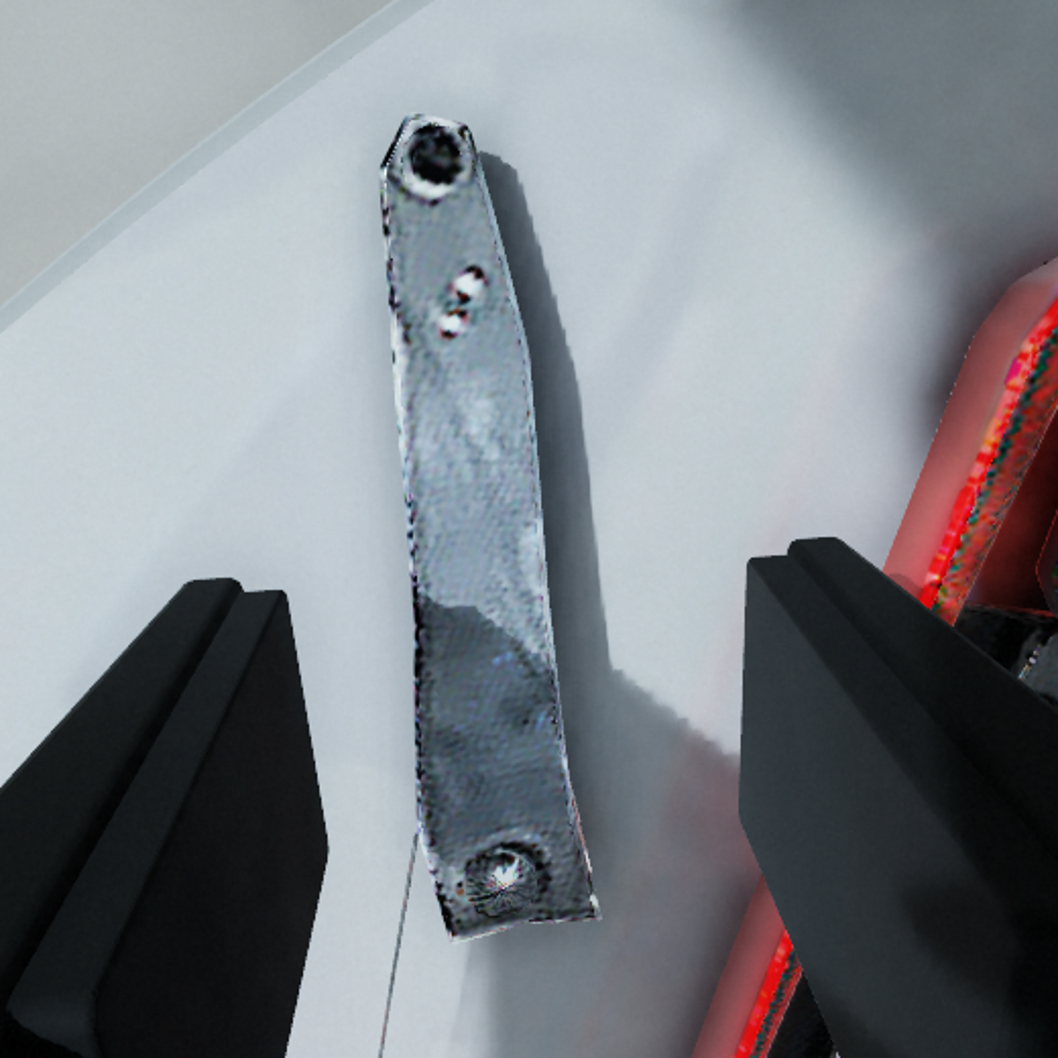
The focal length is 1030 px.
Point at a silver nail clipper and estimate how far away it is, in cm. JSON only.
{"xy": [497, 688], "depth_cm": 9.8}
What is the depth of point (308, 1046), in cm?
12.6
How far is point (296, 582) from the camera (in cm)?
10.6
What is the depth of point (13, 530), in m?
0.101
